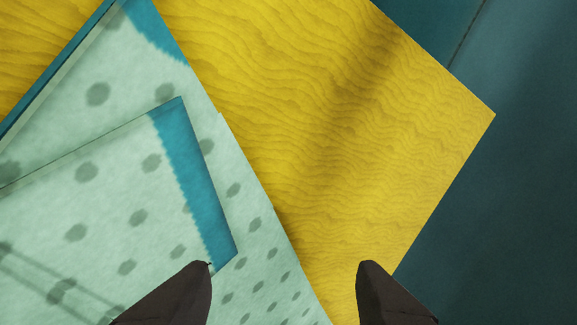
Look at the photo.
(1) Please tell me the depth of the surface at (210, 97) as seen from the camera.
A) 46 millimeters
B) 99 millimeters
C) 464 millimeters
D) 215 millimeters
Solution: D)
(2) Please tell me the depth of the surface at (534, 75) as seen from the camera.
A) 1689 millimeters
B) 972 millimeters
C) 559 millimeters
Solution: C)
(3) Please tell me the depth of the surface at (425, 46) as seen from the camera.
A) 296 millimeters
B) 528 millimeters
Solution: B)
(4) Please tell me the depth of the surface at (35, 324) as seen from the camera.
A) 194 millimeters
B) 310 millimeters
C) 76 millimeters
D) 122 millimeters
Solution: A)
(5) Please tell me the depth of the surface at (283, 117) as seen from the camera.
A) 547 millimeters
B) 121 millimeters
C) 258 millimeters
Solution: C)
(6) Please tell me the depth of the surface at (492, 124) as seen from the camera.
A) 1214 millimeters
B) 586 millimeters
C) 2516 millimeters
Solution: B)
